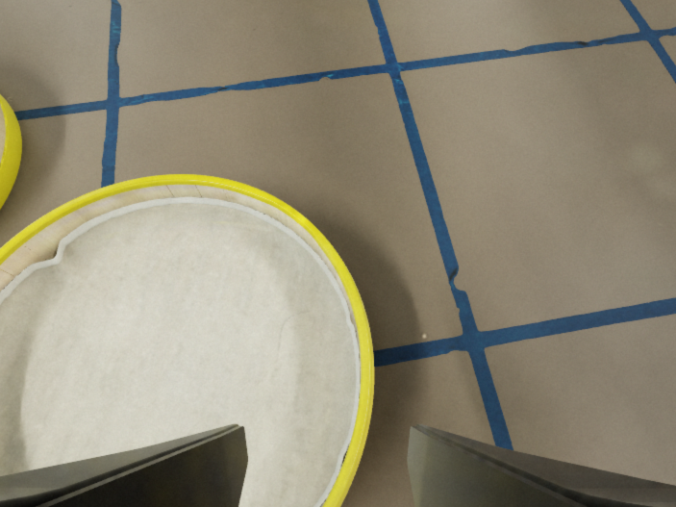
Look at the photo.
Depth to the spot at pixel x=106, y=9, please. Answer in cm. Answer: Estimated at 38.5 centimeters.
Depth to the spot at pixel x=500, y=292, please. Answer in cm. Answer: Estimated at 28.2 centimeters.
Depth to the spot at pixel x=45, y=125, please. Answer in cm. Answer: Estimated at 33.2 centimeters.
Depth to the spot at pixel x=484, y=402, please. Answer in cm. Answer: Estimated at 25.5 centimeters.
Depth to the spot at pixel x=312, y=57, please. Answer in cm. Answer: Estimated at 36.3 centimeters.
